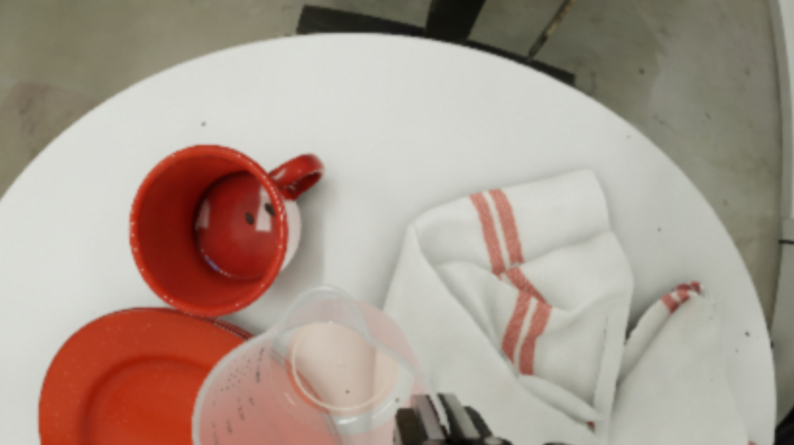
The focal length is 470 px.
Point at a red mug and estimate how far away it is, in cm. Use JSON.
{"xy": [167, 238], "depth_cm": 28.1}
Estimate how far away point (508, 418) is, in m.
0.277
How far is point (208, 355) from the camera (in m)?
0.307
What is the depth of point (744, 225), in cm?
95.3
